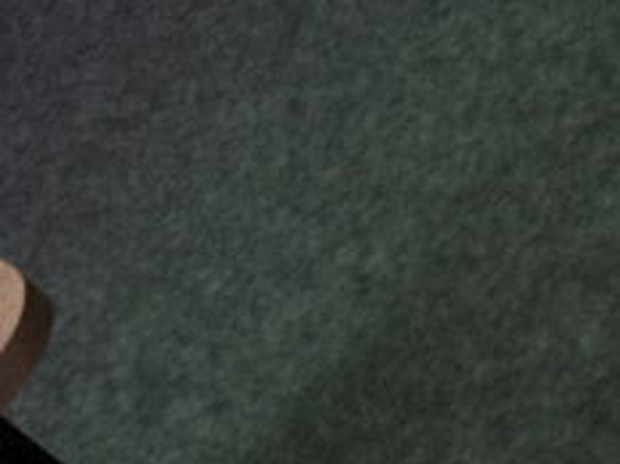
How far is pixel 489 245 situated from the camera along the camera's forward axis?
221.2 centimetres

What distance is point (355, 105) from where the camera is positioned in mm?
2397

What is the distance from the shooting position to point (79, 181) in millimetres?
2573

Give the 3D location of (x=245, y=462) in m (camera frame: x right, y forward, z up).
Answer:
(-0.039, 2.246, -0.141)

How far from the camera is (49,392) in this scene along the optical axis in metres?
2.44

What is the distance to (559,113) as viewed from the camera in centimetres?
224.4

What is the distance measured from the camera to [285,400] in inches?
88.81

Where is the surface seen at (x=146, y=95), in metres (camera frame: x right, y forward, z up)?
(-0.115, 2.582, 0.096)

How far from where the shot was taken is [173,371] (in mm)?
2356

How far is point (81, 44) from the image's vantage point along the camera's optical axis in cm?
268.5

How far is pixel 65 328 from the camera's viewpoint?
2.47 metres
